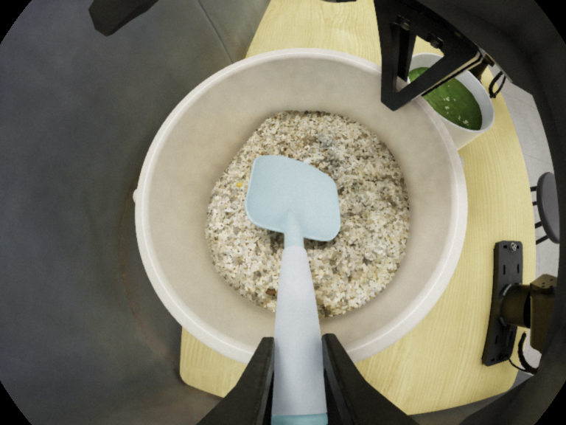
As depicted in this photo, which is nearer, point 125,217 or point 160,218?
point 160,218

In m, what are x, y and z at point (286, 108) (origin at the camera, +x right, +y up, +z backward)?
(0.003, 0.103, -0.210)

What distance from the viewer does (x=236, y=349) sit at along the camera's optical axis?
4.13 inches

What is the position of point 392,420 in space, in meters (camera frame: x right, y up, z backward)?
(0.027, -0.051, -0.034)

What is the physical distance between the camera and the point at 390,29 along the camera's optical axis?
0.094 m

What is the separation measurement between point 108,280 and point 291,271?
0.201 m

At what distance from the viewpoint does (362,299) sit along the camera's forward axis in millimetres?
146

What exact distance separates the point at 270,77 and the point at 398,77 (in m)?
0.104

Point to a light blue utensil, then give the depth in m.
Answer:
(301, 197), 0.186 m

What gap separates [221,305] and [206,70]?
32.0cm

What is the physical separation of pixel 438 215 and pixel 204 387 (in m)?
0.367

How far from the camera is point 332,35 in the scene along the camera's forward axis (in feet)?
1.261

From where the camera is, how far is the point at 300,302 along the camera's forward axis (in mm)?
100

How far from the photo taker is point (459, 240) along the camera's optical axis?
0.101 metres

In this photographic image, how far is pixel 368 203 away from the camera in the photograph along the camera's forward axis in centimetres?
17.1

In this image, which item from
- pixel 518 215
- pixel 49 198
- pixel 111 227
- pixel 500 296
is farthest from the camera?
pixel 518 215

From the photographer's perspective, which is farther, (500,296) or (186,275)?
(500,296)

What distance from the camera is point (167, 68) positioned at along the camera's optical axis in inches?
8.31
